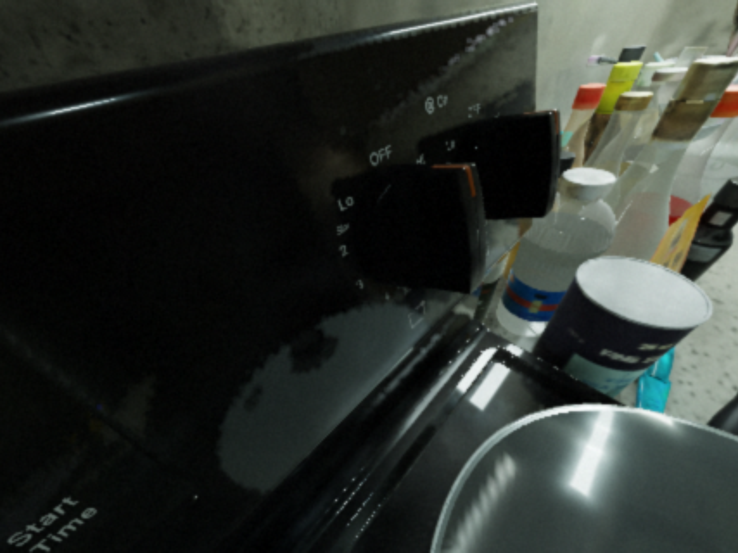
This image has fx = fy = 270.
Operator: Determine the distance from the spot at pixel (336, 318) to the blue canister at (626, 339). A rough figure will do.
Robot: 27 cm
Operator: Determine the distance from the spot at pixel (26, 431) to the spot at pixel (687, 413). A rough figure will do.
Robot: 49 cm
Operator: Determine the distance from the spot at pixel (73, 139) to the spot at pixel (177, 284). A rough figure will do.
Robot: 4 cm
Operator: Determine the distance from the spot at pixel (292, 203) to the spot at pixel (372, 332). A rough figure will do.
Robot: 7 cm
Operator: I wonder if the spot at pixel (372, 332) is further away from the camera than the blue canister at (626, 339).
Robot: no
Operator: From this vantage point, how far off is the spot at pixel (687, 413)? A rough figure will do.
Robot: 31 cm
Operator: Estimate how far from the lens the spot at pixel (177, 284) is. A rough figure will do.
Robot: 7 cm
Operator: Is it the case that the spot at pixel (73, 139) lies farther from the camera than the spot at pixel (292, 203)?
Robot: no
